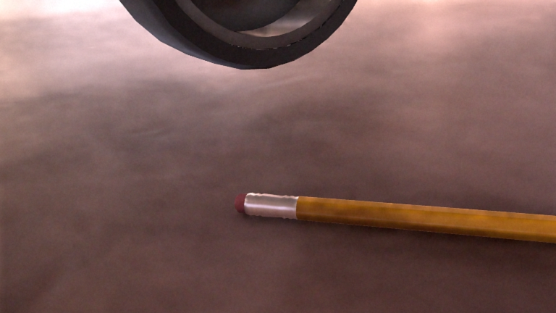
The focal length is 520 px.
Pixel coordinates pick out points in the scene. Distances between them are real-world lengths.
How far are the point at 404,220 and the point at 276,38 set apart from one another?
13.9cm

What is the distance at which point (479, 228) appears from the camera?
151mm

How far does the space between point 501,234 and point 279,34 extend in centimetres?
15.8

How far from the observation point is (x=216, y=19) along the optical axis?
0.889 ft

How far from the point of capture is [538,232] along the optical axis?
0.15 metres

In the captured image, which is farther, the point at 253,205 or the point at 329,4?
the point at 329,4

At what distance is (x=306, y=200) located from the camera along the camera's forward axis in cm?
16.8

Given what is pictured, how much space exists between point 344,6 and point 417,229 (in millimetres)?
162

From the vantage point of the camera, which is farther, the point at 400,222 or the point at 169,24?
the point at 169,24

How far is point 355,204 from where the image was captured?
0.16 metres

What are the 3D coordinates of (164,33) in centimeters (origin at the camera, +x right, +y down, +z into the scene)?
(-5.3, -5.7, 24.2)

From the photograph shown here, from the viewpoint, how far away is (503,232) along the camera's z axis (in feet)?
0.49

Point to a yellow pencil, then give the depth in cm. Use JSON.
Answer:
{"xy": [365, 213], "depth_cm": 16.1}

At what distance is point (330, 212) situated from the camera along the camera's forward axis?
0.539 feet

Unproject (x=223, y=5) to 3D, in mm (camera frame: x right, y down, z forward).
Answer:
(-29, -79, 271)

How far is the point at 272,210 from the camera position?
0.559 ft

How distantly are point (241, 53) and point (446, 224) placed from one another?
141mm

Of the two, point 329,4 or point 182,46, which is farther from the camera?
point 329,4
